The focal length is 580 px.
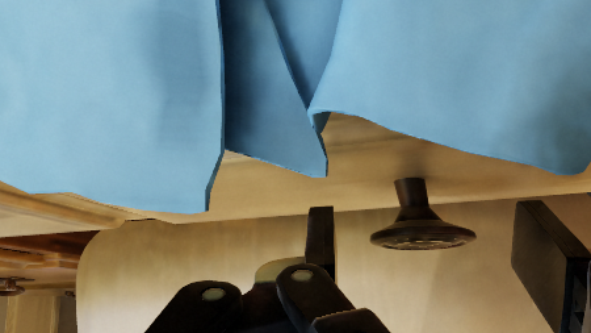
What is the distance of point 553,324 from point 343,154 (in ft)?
0.22

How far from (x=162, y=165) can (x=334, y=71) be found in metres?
0.03

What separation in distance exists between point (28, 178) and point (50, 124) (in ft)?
0.04

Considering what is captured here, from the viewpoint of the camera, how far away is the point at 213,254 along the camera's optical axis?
48.1 cm

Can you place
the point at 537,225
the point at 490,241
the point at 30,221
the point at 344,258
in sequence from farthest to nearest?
the point at 344,258
the point at 490,241
the point at 30,221
the point at 537,225

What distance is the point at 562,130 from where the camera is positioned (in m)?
0.08

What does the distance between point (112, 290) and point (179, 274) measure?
64 millimetres

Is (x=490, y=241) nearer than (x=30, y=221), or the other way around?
(x=30, y=221)

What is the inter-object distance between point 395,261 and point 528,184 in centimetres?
24.5

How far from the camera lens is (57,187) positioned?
99 mm

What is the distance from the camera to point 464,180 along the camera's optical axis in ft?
0.57

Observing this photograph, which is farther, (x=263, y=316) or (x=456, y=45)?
(x=263, y=316)

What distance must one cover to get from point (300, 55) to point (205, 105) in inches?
0.69

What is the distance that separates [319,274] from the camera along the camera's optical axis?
122 millimetres

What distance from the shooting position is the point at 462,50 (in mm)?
76

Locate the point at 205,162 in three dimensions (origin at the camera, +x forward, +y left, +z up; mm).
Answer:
(92, 14, 1)

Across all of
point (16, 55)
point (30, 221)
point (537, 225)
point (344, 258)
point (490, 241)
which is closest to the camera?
point (16, 55)

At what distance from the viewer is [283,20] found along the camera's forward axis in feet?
0.31

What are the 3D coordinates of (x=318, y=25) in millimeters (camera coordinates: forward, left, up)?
(92, -4, 22)

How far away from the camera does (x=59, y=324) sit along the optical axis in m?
1.06

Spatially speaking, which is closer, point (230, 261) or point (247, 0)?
point (247, 0)

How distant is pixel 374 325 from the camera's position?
3.83 inches

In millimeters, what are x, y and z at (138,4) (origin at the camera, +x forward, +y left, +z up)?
(92, 24, 25)
